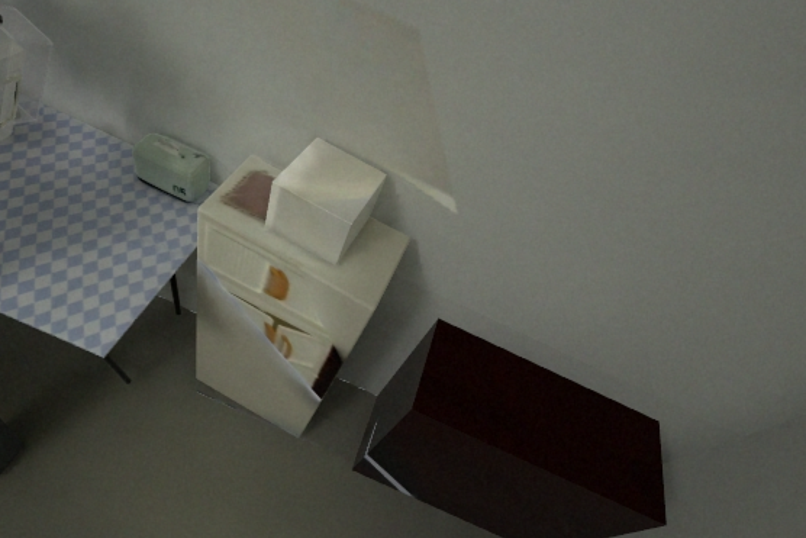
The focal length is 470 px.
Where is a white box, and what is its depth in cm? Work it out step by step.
Location: (342, 200)
Endpoints: (296, 245), (346, 153)
Span in pixels = √((346 - 296)² + (245 - 153)²) = 105 px
Real span ≈ 24.5 cm
Distance = focal length · real span / span in pixels = 470 · 24.5 / 105 = 109.7 cm
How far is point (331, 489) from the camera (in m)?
1.704
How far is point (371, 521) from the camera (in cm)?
168.4
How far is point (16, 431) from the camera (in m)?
1.523
